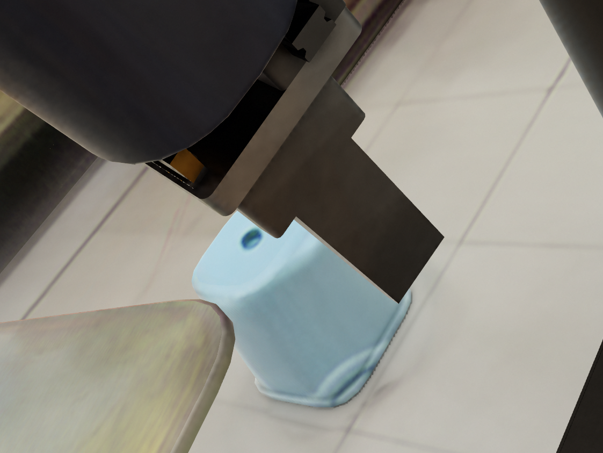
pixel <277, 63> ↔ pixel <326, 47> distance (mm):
10
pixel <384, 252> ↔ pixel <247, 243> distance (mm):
1401
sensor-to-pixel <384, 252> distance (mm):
228
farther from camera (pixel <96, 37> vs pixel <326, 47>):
pixel <326, 47>
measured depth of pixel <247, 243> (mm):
1625
